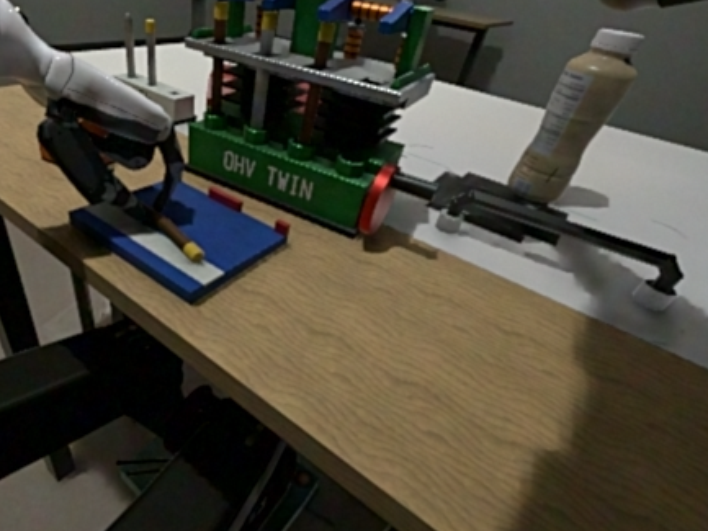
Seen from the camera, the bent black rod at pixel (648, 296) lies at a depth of 44.7 cm.
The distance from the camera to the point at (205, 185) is 44.2 cm.
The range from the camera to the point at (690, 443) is 32.0 cm.
